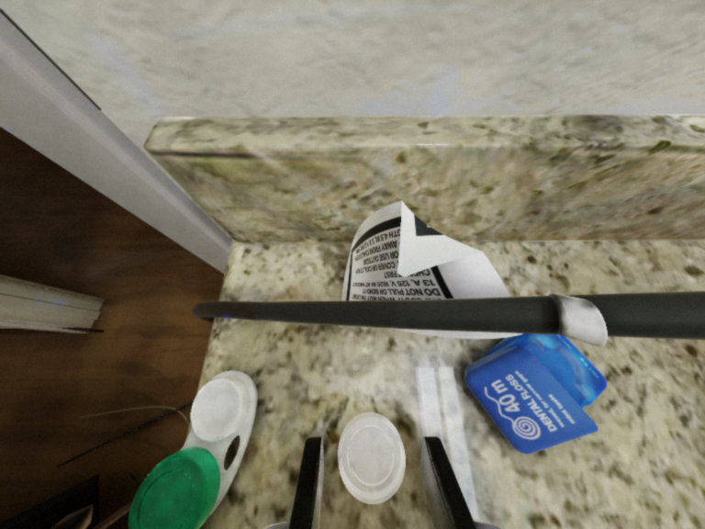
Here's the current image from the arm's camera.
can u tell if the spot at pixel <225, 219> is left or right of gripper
Left
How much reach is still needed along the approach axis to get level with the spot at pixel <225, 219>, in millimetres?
Around 51 millimetres
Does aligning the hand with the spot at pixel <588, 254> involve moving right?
Yes
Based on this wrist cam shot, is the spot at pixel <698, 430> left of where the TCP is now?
No
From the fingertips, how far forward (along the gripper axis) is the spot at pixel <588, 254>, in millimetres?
Around 72 millimetres
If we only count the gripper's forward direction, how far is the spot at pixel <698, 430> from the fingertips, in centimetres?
Around 1.3 centimetres
